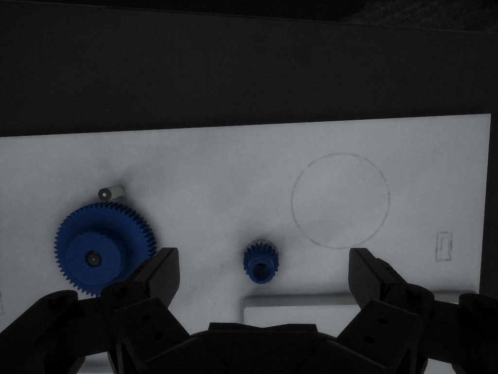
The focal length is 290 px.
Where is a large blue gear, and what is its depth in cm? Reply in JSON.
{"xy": [117, 235], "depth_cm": 17.6}
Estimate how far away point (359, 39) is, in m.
0.17
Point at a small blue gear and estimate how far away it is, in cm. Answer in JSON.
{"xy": [265, 271], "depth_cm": 17.8}
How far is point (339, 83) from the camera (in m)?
0.18
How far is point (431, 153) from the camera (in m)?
0.18
